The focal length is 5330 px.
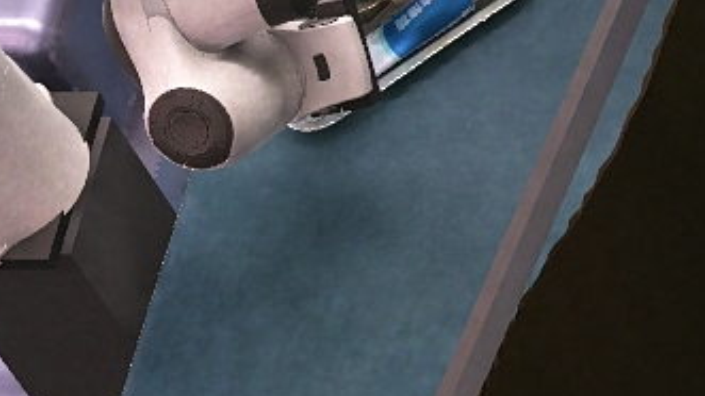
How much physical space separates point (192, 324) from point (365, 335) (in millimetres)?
158

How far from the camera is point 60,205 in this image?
4.471m

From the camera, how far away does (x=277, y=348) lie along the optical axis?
14.189 ft

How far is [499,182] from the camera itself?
434.2 cm

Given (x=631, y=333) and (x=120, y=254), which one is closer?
(x=631, y=333)

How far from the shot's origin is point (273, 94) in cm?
415.7

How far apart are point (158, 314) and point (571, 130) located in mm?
1408

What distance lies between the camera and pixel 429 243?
4331 mm

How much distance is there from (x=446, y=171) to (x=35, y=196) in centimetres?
35.3

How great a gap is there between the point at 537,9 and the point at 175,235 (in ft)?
1.163

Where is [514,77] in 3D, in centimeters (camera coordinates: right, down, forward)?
(13.3, -9.9, 439.9)

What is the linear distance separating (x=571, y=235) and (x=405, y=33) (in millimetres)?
1435

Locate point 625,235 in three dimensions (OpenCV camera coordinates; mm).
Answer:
(156, 21, 3059)

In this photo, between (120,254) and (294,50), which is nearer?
(294,50)

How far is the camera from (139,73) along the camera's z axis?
13.568 feet

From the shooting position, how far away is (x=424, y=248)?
170.48 inches

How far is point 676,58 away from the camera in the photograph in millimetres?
3076

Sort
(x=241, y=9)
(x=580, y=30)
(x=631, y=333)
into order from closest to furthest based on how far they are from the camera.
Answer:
1. (x=631, y=333)
2. (x=241, y=9)
3. (x=580, y=30)

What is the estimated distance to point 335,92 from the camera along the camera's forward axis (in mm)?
4219

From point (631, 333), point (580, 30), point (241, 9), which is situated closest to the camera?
point (631, 333)

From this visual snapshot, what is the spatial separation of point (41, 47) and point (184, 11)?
0.496 metres

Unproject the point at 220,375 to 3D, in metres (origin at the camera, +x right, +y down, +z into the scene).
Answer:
(-0.107, 0.144, 4.330)
